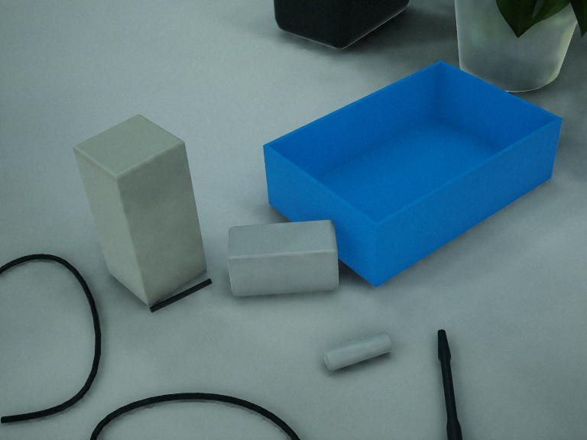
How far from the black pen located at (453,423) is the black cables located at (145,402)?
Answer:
About 21.8 centimeters
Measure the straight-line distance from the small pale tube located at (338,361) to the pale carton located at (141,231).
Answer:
About 17.8 centimeters
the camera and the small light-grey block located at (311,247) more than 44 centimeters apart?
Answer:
Yes
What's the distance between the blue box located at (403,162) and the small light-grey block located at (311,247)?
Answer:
About 19.4 centimeters
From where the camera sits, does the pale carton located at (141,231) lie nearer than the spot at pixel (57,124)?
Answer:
Yes
